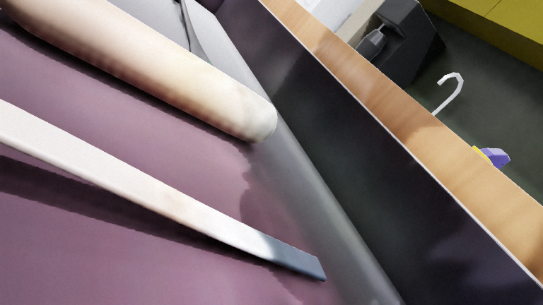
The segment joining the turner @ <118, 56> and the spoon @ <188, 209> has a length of 0.064 m.
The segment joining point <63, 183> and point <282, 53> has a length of 0.245 m.
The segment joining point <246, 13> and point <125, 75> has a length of 0.272 m.
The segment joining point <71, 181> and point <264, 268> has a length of 0.061 m.
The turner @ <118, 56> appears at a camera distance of 0.116 m.
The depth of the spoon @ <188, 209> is 0.086 m.
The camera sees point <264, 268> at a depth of 0.106 m.
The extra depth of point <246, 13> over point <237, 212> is 0.245 m.
